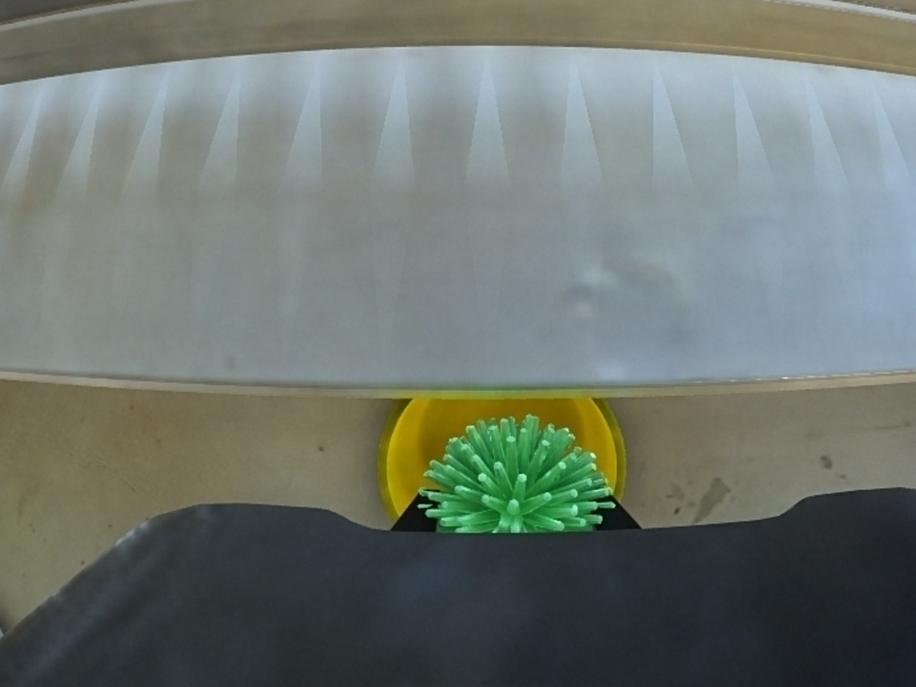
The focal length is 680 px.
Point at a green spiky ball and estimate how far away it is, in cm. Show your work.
Position in the image: (546, 489)
Opposite edges: (424, 473), (602, 473)
Span in the image = 602 − 424 = 178 px
Actual span ≈ 3.5 cm
Distance = focal length × actual span ÷ span in the image = 680 × 3.5 ÷ 178 = 13.4 cm
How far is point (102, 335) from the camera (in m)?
0.132
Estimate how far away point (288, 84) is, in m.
0.153
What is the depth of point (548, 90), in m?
0.153
